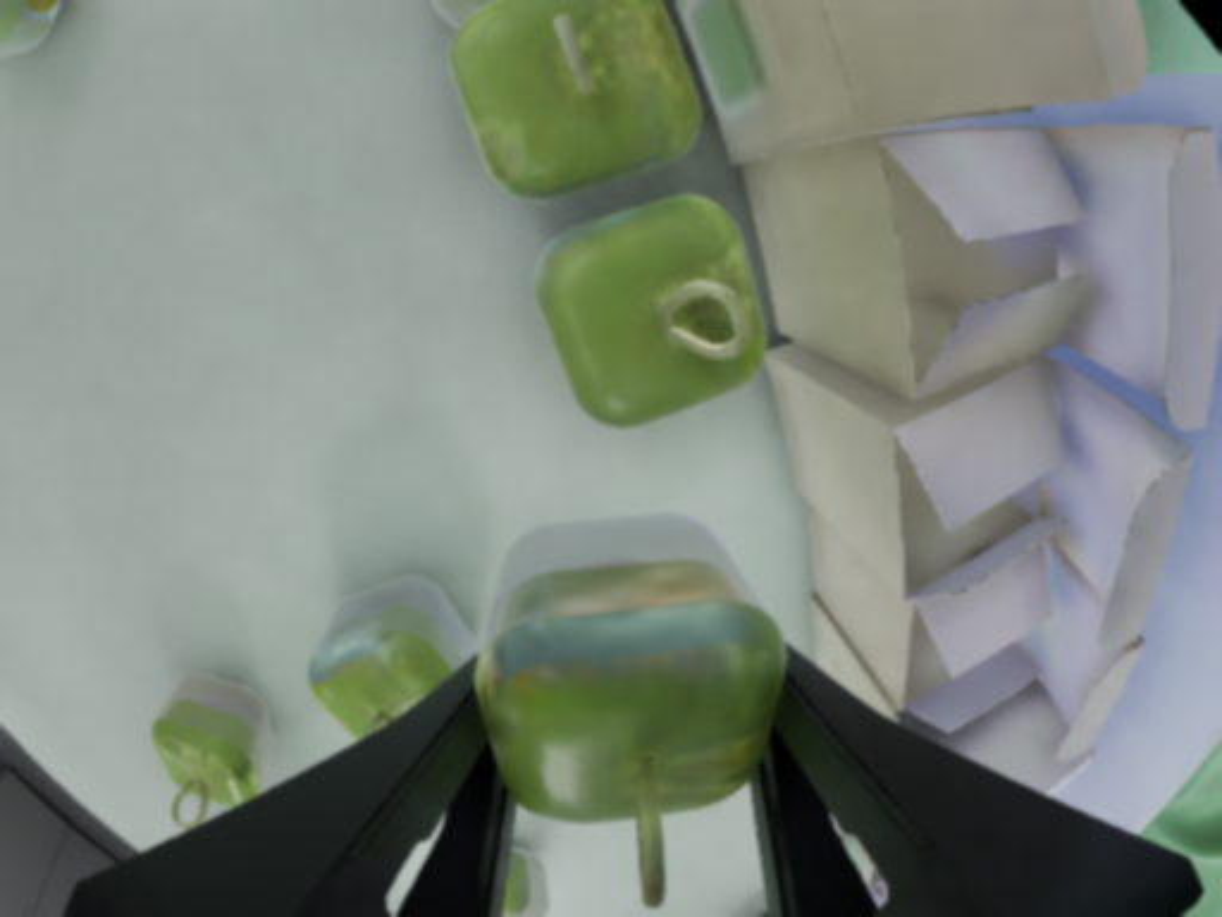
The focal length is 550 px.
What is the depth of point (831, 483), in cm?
14.3
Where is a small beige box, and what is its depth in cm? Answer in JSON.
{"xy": [1082, 447], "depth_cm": 9.1}
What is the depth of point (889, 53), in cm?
5.8
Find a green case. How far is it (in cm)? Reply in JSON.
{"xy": [631, 290], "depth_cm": 10.2}
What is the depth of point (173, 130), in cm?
10.2
